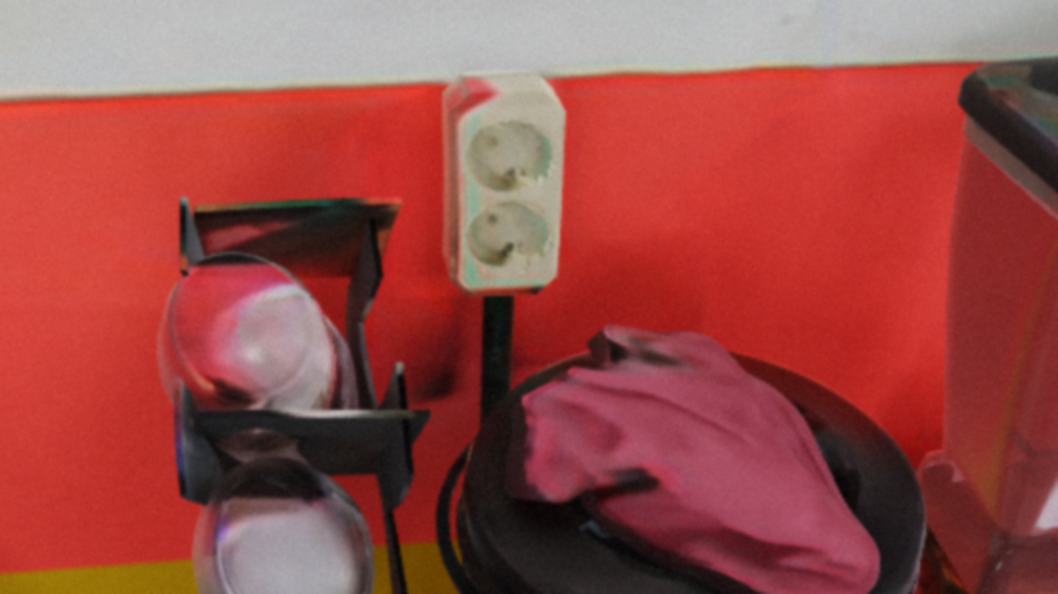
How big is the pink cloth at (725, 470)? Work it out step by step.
Physical span ~ 15.8 cm
Edge pixels: (544, 386), (873, 540)
Span in pixels = sqrt((873 - 544)**2 + (540 - 386)**2) = 363 px
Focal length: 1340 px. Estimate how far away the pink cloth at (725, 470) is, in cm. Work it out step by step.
Distance = focal length * physical span / span in pixels = 1340 * 15.8 / 363 = 58.3 cm
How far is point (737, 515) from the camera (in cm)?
57.1
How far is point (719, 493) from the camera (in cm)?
57.3
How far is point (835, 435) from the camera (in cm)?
64.2
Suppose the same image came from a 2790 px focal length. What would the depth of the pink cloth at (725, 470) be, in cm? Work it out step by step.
Distance = focal length * physical span / span in pixels = 2790 * 15.8 / 363 = 121.4 cm
